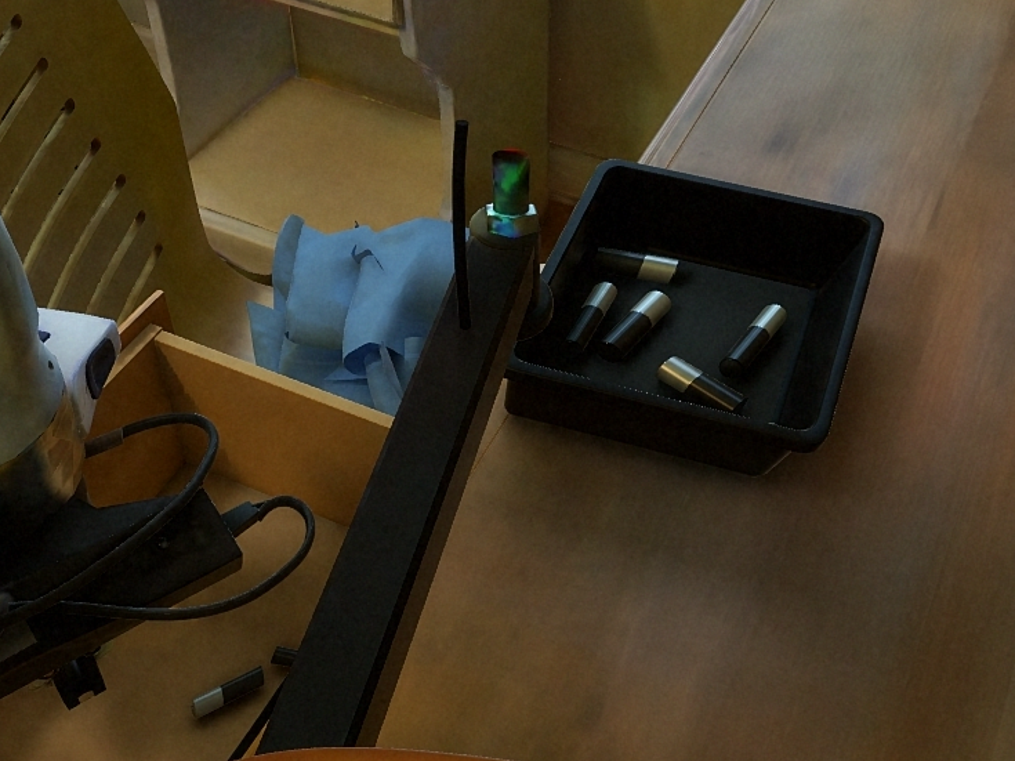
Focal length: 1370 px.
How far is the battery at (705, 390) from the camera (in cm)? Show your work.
True size ≈ 4.8 cm
Edges: (662, 364), (739, 410)
Size in the image = √((739 − 662)² + (410 − 364)²) = 90 px
Distance = focal length × true size ÷ size in the image = 1370 × 4.8 ÷ 90 = 73.1 cm
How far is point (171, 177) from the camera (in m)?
1.157
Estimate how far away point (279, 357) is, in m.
1.084
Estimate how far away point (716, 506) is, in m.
0.674
